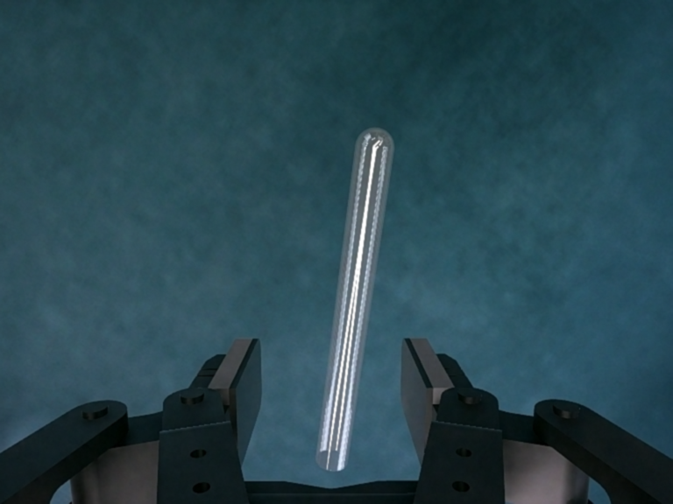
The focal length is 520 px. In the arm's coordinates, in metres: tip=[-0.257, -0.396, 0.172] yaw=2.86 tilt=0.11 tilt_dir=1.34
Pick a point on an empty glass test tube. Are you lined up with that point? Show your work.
Empty glass test tube: at (357, 299)
Going straight down, the gripper lands at: (329, 243)
Error right in the image ≈ 0.015 m
Error up in the image ≈ -0.025 m
Image right, in the arm's axes = (cos(yaw), sin(yaw)) = (cos(2.86), sin(2.86)) = (-0.961, 0.278)
Image up, in the arm's axes = (-sin(yaw), cos(yaw)) = (-0.278, -0.961)
Move = error right × image right + error up × image up = 0.015 × (-0.961, 0.278) + (-0.025) × (-0.278, -0.961) = (-0.007, 0.028) m
New position = tip + move = (-0.257, -0.396) + (-0.007, 0.028) = (-0.264, -0.368) m
Length of the move = √((-0.007)² + 0.028²) = 0.029 m
Lined up (within 0.02 m)? 0.029 ≥ 0.02, so no
